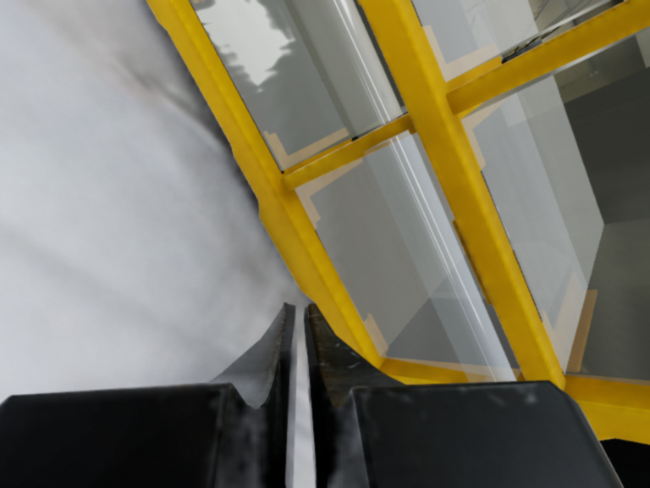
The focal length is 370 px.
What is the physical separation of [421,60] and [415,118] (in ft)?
0.057

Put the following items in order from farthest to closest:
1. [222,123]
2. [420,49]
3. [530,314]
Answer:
[222,123], [530,314], [420,49]

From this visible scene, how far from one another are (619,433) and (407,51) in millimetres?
154

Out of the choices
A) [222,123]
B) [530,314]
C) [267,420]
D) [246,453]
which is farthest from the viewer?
[222,123]

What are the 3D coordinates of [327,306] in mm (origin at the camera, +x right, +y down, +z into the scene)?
(1, 35, 209)

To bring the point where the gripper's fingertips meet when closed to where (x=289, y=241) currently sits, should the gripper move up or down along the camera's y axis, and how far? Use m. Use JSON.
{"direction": "up", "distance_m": 0.024}

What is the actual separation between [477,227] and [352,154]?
5.8 cm

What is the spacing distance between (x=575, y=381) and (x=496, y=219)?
0.249ft

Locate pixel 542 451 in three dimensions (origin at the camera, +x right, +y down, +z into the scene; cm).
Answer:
(1.7, 1.7, 2.9)

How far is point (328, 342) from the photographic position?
99 mm

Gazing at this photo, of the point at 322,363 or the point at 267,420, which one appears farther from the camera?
the point at 322,363

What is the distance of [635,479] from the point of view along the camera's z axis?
2.496 feet

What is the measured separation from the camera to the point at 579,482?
28mm

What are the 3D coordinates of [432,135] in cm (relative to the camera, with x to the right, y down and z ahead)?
(3.6, -3.6, 12.3)

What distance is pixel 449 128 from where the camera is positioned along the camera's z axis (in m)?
0.119

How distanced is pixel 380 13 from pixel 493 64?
0.073m

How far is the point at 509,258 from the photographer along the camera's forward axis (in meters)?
0.132

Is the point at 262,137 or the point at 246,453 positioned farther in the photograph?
the point at 262,137

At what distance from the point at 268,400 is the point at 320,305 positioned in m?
0.147

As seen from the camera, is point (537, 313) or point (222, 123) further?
point (222, 123)

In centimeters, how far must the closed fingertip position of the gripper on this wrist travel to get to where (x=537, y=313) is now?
9.1

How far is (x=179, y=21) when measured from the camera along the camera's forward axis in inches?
6.61

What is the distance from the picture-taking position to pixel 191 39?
16.9 cm

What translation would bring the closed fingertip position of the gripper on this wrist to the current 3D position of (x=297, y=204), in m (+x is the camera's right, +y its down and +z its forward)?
(-0.004, -0.043, 0.053)

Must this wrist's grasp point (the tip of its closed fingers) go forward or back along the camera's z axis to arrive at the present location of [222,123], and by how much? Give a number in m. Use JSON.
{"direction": "forward", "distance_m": 0.044}

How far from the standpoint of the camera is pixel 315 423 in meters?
0.079

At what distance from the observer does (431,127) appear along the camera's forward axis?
4.79 inches
